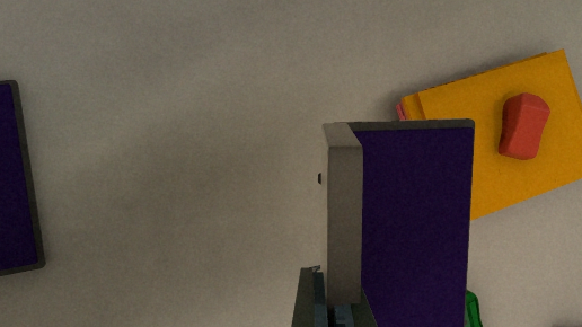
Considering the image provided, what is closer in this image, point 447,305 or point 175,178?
point 447,305

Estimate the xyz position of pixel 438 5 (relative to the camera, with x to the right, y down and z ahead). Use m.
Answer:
(0.093, -0.100, 0.364)

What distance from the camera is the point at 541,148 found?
334mm

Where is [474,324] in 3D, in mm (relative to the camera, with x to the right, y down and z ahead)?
(105, 92, 330)

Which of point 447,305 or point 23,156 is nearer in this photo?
point 447,305

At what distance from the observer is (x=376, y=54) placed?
1.143 ft

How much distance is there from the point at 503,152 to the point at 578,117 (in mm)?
61

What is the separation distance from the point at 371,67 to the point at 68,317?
0.704ft

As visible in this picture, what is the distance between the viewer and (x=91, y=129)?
302 millimetres

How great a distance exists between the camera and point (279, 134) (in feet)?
1.073

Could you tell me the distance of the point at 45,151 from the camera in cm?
29.5

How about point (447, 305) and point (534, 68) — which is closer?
point (447, 305)

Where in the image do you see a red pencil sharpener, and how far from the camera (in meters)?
(532, 116), 0.314 meters

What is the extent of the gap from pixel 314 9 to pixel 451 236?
6.99 inches

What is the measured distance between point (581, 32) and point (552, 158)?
0.368ft

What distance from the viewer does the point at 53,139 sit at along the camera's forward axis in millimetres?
296

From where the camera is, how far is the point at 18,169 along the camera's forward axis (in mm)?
283

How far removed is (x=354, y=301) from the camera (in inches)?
5.64
